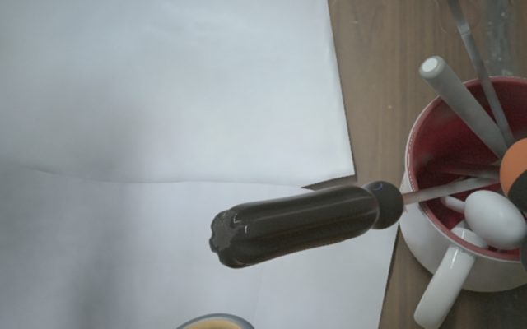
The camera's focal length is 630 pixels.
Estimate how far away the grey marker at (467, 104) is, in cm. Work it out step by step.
Real size ≈ 1.1 cm
Edges: (457, 114), (475, 98)
Size in pixels = sqrt((475 - 457)^2 + (114 - 98)^2) = 24 px
Depth = focal length * real size / size in pixels = 630 * 1.1 / 24 = 28.9 cm
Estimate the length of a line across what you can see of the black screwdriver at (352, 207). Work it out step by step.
Real size ≈ 2.0 cm
Edges: (347, 185), (360, 235)
Size in pixels = sqrt((360 - 347)^2 + (235 - 185)^2) = 52 px
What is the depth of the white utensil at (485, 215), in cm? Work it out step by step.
Real size ≈ 2.1 cm
Edges: (472, 230), (503, 196)
Size in pixels = sqrt((503 - 472)^2 + (230 - 196)^2) = 46 px
Depth = focal length * real size / size in pixels = 630 * 2.1 / 46 = 28.8 cm
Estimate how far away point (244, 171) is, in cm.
40.4
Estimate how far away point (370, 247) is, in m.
0.369
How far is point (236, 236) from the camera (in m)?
0.201
